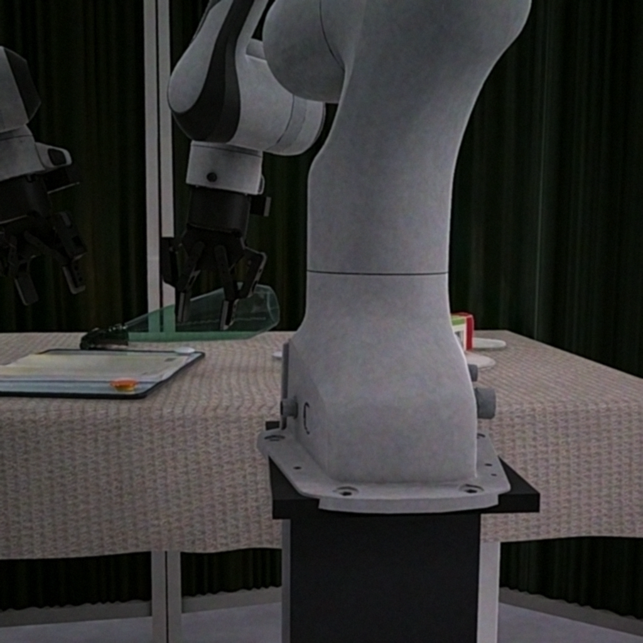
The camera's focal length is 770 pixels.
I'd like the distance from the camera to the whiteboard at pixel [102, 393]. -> 2.6 ft.
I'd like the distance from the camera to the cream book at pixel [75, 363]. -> 3.2 ft.
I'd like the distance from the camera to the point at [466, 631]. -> 1.9 ft.
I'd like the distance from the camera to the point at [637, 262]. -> 4.9 ft.
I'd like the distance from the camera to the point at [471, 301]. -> 5.5 ft.
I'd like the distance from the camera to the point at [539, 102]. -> 5.1 ft.
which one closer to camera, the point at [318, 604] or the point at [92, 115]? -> The point at [318, 604].
